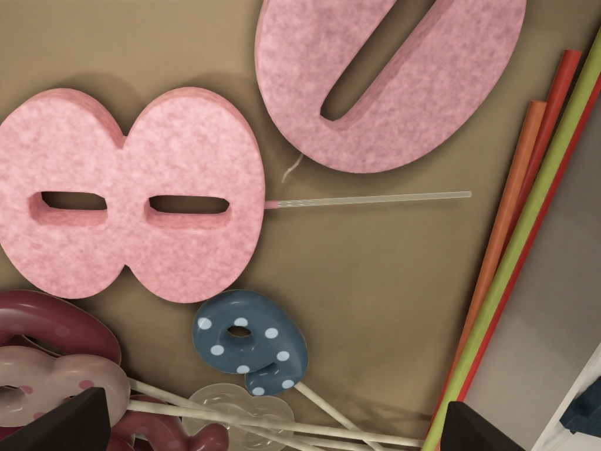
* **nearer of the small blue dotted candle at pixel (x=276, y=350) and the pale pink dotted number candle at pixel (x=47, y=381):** pale pink dotted number candle
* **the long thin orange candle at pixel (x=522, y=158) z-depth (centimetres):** 14.9
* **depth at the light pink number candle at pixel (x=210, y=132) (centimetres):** 12.2
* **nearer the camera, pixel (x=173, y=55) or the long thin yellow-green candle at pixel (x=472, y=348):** pixel (x=173, y=55)
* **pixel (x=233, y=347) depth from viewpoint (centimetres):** 16.4
